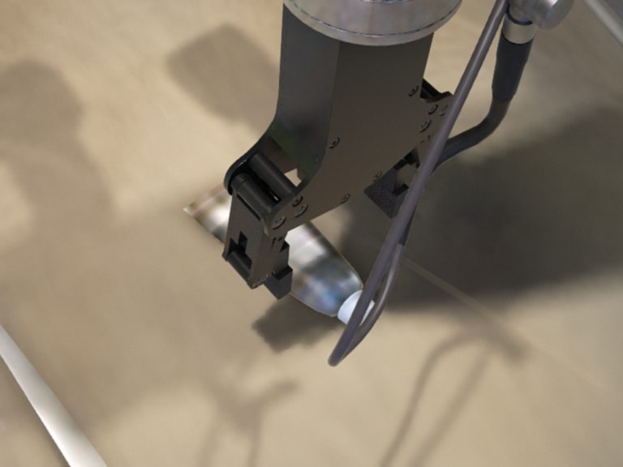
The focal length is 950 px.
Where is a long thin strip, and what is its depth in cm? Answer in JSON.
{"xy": [55, 417], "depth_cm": 39.7}
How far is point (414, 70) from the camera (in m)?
0.31
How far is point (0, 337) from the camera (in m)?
0.42
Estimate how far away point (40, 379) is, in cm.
40.8
